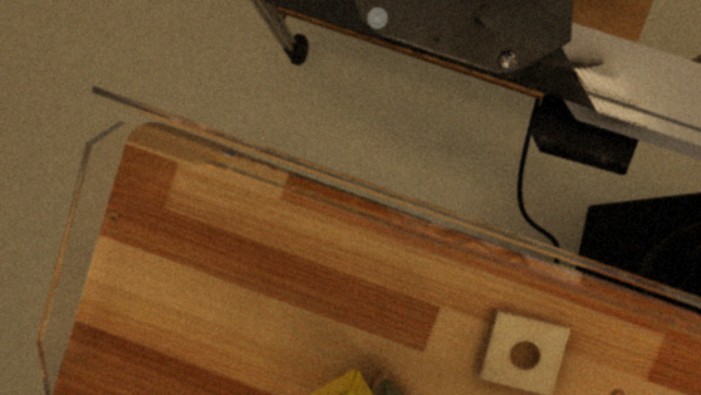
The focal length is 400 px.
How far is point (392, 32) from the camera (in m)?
0.214
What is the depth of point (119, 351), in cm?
26.2
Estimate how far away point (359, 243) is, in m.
0.249
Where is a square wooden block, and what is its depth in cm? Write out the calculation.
Position in the image: (524, 378)
Endpoints: (484, 342), (561, 361)
Apparent span = √((561 - 484)² + (361 - 342)²) = 79 px
Physical span ≈ 4.5 cm
Distance from the camera = focal length · physical span / apparent span = 400 · 4.5 / 79 = 22.8 cm
